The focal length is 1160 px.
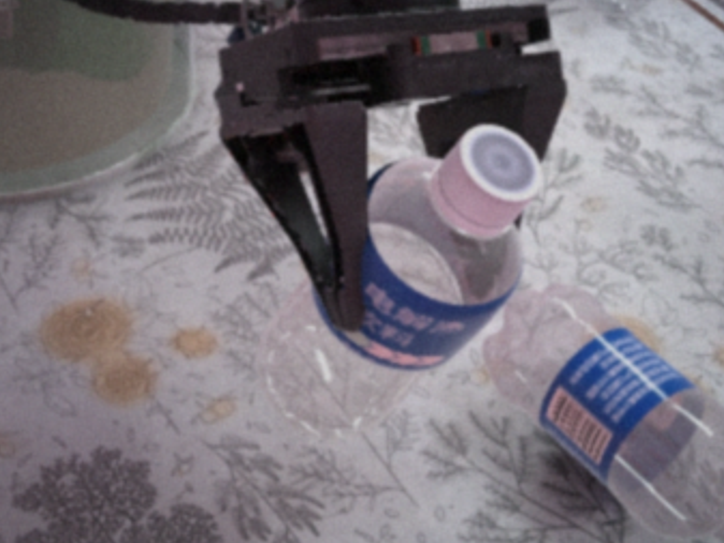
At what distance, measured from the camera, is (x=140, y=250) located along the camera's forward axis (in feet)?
2.05

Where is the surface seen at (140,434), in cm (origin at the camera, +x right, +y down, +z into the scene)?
(-10.1, 7.4, 53.1)

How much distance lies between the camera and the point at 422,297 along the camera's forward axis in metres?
0.38

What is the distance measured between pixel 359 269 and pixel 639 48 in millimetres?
455

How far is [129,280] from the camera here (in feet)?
1.99

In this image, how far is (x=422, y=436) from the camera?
0.53 m

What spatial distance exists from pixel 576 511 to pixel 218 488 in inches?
6.15

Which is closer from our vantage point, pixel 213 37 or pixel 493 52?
pixel 493 52

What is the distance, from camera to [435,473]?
1.688ft

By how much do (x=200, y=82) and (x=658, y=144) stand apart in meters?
0.29

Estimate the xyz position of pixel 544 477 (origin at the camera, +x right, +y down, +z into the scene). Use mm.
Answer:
(81, 91, 513)

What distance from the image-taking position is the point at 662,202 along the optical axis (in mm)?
652

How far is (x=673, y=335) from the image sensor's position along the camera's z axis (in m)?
0.58

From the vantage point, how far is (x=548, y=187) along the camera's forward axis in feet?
2.17

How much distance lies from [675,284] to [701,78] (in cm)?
20.1

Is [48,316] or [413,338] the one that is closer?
[413,338]

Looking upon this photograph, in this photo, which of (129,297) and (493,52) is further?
(129,297)

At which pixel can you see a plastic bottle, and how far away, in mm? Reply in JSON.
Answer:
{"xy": [428, 325], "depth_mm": 385}
